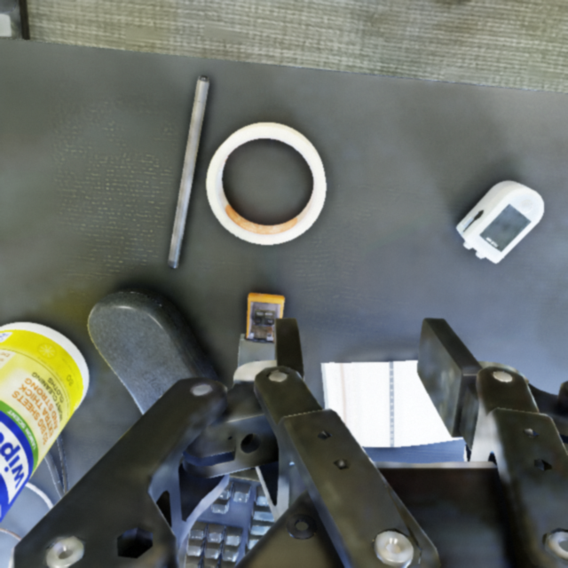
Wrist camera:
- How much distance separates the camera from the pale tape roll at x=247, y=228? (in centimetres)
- 41.1 centimeters
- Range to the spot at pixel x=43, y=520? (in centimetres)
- 8.0 centimeters
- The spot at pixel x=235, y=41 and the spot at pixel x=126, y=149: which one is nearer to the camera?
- the spot at pixel x=126, y=149
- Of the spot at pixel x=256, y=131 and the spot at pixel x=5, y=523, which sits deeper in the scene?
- the spot at pixel x=5, y=523
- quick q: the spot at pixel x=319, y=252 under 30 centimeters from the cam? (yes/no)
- no
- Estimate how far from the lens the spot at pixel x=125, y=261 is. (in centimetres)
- 44.9 centimeters
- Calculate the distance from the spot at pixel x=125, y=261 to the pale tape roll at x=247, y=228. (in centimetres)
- 12.1 centimeters
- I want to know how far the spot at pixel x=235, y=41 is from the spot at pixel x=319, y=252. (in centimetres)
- 76.8 centimeters
